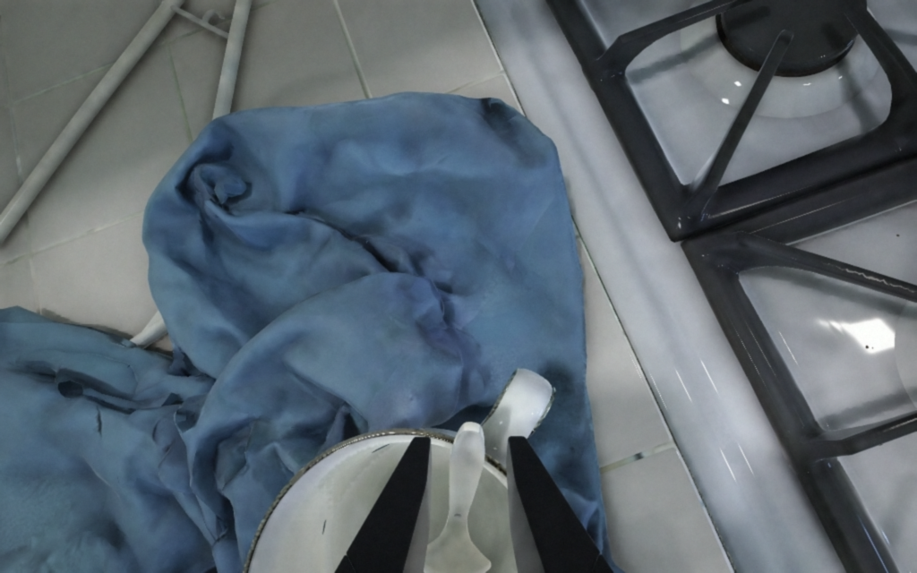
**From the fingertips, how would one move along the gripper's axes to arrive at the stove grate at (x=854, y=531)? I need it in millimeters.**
171 millimeters right, then 107 millimeters down, then 46 millimeters forward

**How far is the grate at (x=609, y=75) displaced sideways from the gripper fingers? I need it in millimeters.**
85 millimeters right

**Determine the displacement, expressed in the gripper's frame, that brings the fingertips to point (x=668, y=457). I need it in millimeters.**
96 millimeters right, then 93 millimeters down, then 74 millimeters forward

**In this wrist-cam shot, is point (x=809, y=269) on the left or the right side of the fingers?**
right

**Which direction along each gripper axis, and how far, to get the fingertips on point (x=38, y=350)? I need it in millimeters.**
215 millimeters left, then 60 millimeters down, then 113 millimeters forward

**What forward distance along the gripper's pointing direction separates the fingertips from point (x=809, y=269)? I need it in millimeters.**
approximately 120 millimeters

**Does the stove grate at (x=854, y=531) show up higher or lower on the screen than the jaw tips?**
lower

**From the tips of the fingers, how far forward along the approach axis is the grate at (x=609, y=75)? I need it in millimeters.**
approximately 227 millimeters

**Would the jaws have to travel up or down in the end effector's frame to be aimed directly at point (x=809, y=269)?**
down

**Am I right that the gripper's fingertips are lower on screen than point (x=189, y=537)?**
no

